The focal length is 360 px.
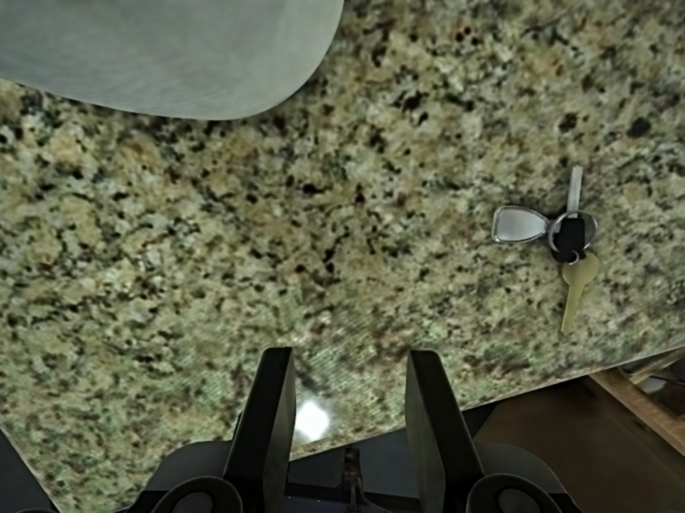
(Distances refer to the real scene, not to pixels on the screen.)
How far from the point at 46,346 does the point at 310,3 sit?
0.818 ft

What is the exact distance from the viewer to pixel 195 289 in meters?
0.22

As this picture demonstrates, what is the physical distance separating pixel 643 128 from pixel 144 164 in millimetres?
279

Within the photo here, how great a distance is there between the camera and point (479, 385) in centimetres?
24.7

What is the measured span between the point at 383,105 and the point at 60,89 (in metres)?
0.14

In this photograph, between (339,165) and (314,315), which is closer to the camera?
(339,165)

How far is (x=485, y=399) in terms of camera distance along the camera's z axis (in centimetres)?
25.2

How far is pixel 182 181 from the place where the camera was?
20.1 centimetres

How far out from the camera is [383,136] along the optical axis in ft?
0.66

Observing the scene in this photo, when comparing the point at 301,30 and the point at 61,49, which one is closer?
the point at 61,49

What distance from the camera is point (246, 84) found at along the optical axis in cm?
11.6

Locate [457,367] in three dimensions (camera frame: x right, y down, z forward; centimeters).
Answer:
(7.6, 7.4, 24.2)

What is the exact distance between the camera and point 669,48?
0.637ft

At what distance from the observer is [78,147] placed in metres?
0.19

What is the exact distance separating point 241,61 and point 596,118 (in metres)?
0.20

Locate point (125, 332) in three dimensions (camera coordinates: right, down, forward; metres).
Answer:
(-0.134, 0.047, 0.225)

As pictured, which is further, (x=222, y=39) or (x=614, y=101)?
(x=614, y=101)

